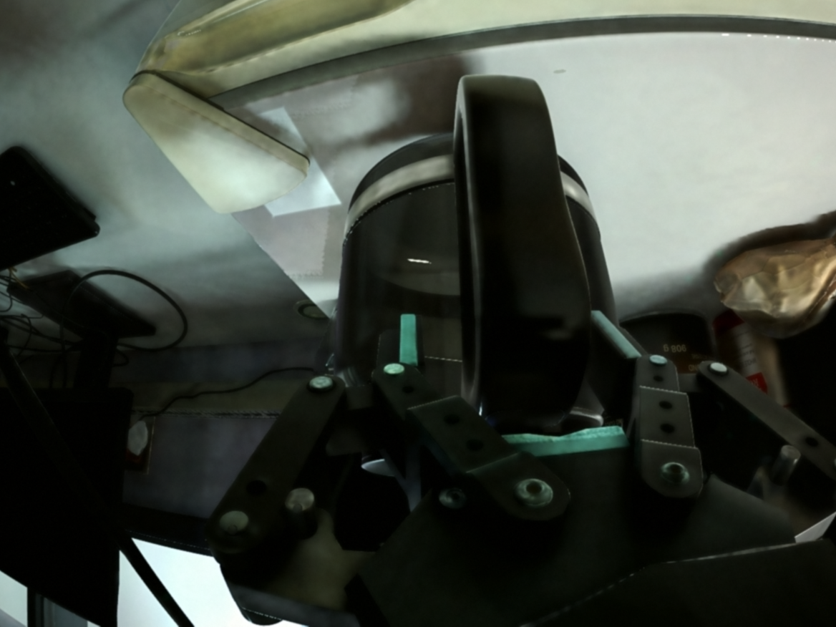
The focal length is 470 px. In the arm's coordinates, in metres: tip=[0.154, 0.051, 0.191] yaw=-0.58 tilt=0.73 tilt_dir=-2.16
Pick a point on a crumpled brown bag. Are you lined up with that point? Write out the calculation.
Crumpled brown bag: pixel (773, 282)
Going straight down, the gripper lands at: (482, 143)
Error right in the image ~ 0.248 m
Error up in the image ~ -0.102 m
Image right, in the arm's axes = (cos(yaw), sin(yaw)) = (cos(-0.58), sin(-0.58)) = (0.836, -0.548)
Image up, in the arm's axes = (-sin(yaw), cos(yaw)) = (0.548, 0.836)
Move = error right * image right + error up * image up = 0.248 * (0.836, -0.548) + (-0.102) * (0.548, 0.836) = (0.151, -0.221) m
Goal = tip + move = (0.154, 0.051) + (0.151, -0.221) = (0.305, -0.170) m
Length of the move = sqrt(0.151**2 + (-0.221)**2) = 0.268 m
Lined up (within 0.02 m)? 0.268 >= 0.02, so no
